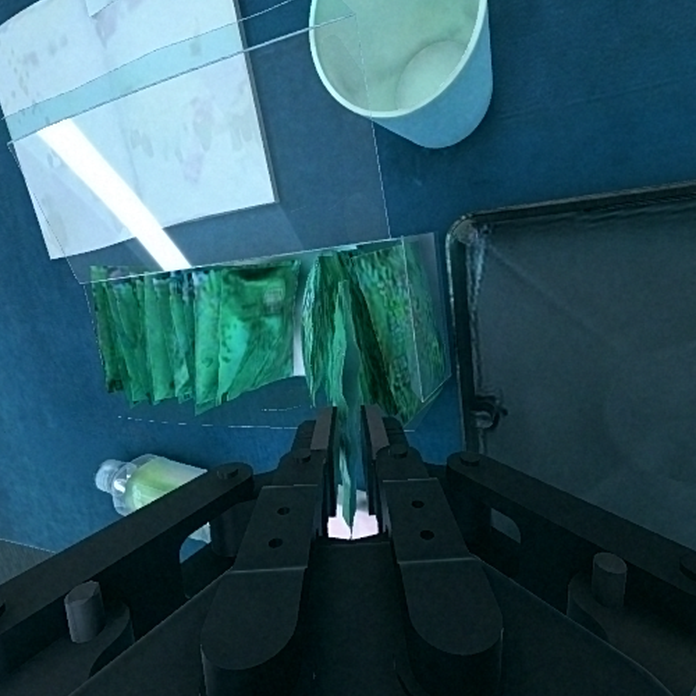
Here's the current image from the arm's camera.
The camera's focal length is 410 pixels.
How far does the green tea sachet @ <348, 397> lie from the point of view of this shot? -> around 16 cm
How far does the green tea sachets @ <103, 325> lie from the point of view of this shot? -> around 32 cm
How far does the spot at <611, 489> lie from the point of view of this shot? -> around 28 cm
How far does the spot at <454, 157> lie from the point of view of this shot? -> around 27 cm
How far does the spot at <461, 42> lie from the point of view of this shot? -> around 24 cm
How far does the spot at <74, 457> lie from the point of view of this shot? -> around 53 cm
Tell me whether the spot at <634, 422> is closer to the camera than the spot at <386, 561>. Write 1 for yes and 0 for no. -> 0
